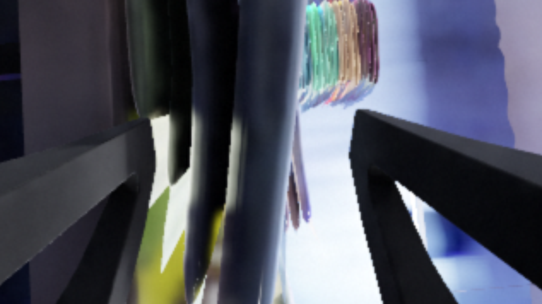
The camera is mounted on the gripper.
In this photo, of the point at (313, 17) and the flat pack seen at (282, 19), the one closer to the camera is the flat pack seen at (282, 19).
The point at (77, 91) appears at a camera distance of 10.4 cm.
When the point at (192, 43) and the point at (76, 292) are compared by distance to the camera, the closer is the point at (76, 292).
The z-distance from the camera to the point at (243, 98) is 9.2 cm.
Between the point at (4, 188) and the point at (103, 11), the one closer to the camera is the point at (4, 188).
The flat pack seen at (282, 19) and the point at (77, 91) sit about 6.3 cm from each other.
